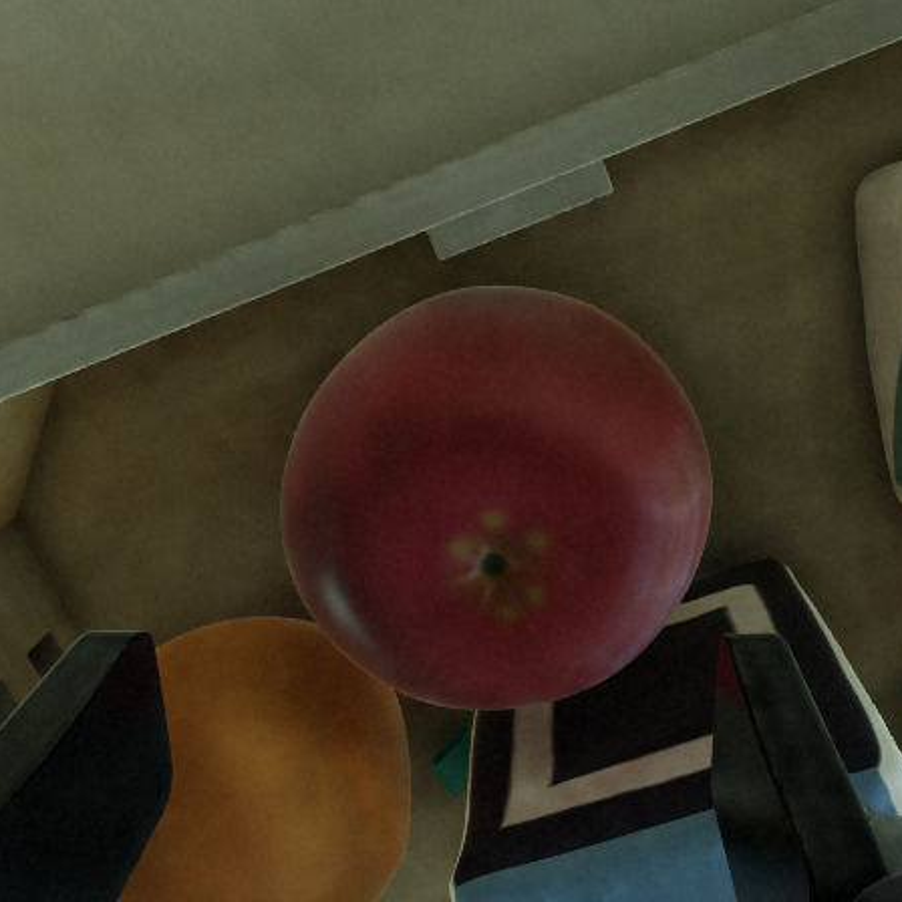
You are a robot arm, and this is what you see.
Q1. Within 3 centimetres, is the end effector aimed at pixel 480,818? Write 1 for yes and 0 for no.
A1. 0

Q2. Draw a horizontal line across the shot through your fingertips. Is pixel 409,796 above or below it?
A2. Pixel 409,796 appears below the fingertips in the shot.

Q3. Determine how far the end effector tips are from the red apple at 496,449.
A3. My estimate: 4.3 centimetres.

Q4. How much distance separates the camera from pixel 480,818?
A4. It's 17.8 centimetres away.

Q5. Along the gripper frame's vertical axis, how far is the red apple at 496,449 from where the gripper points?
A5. The TCP, moving up or down in the tool frame to center on the red apple at 496,449, needs to go 1.5 centimetres up.

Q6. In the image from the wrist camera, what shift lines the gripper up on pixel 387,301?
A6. Move 2.2 centimetres left and 2.4 centimetres up to align with pixel 387,301.

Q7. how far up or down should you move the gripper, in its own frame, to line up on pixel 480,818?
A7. In the end effector's frame, the vertical correction needed to align with pixel 480,818 is 5.9 centimetres down.

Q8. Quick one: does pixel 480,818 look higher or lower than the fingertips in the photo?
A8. In the photo, pixel 480,818 appears lower than the fingertips.

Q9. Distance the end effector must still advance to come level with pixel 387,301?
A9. About 11.3 centimetres, forward only.

